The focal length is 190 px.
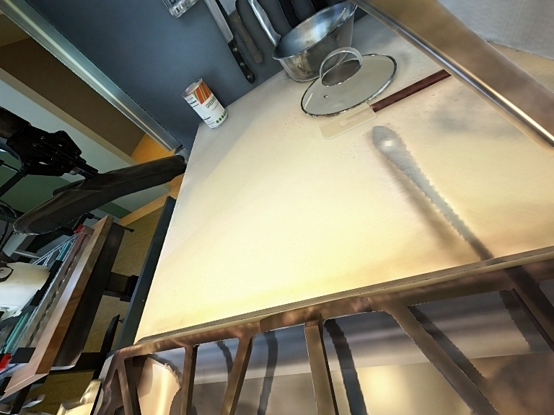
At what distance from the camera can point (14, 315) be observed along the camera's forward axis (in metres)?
0.624

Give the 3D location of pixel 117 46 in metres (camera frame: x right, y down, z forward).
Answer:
(-0.430, -0.436, 0.509)

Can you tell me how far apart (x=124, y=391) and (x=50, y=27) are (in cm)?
83.6

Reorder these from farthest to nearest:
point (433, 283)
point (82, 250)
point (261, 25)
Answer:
point (82, 250) → point (261, 25) → point (433, 283)

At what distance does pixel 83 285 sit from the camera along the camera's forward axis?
2.261ft

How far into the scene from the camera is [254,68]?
1.889ft

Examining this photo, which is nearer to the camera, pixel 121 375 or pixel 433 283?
pixel 433 283

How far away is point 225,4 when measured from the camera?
0.455 m

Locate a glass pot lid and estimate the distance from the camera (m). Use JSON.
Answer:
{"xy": [358, 77], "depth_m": 0.327}

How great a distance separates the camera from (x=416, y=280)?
0.156 meters

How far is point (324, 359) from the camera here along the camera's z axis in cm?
13.4

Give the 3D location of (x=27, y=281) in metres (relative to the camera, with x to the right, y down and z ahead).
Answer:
(-0.850, 0.251, 0.639)

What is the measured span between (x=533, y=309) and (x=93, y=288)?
107.3 centimetres

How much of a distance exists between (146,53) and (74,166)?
36.3 cm

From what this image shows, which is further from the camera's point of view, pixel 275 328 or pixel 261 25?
pixel 261 25

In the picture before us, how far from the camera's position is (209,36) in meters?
0.510

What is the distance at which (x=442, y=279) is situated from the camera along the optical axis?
129 millimetres

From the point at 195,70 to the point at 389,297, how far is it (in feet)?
2.363

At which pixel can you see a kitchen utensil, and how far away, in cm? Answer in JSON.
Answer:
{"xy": [368, 112], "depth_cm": 30.0}
